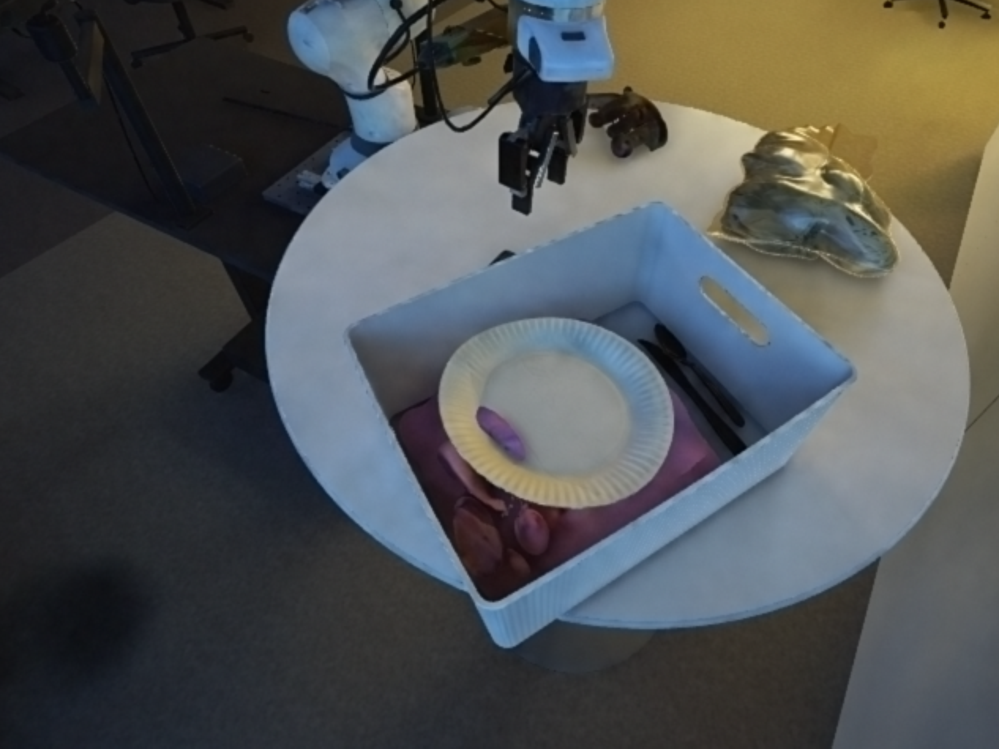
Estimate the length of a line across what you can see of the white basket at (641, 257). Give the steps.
Physical span ≈ 41.6 cm
Edge pixels: (416, 493), (779, 301)
Span in the image = √((779 − 416)² + (493 − 301)²) = 411 px
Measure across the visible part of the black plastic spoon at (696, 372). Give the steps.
Physical span ≈ 15.1 cm
Edge pixels: (653, 328), (744, 421)
Span in the image = √((744 − 653)² + (421 − 328)²) = 130 px
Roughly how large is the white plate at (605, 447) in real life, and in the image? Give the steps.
Physical span ≈ 22.0 cm
Edge pixels: (440, 412), (673, 412)
Span in the image = 673 − 440 = 233 px
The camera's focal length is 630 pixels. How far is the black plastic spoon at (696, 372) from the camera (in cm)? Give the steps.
Depth = focal length × physical span / span in the image = 630 × 15.1 / 130 = 73.2 cm
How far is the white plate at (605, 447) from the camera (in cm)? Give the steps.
Depth = focal length × physical span / span in the image = 630 × 22.0 / 233 = 59.5 cm
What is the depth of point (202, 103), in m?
1.521
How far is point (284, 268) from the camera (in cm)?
86.1
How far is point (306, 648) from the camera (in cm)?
152.3
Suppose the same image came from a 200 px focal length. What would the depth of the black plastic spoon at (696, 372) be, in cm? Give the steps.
Depth = focal length × physical span / span in the image = 200 × 15.1 / 130 = 23.2 cm
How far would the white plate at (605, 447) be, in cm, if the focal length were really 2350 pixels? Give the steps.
Depth = focal length × physical span / span in the image = 2350 × 22.0 / 233 = 221.9 cm
